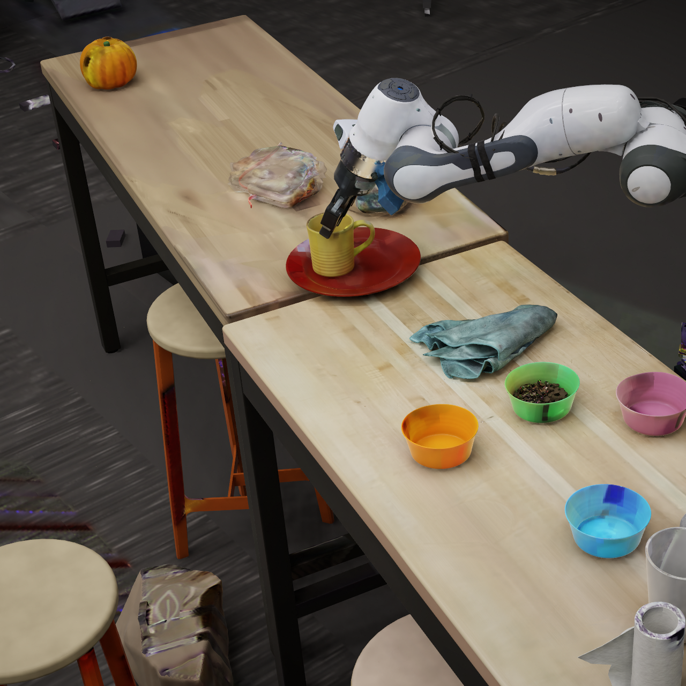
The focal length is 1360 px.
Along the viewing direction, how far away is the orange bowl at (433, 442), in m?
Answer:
Approx. 2.15 m.
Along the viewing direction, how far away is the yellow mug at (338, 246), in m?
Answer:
Approx. 2.57 m.
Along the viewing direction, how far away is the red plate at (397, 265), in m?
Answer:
Approx. 2.62 m.
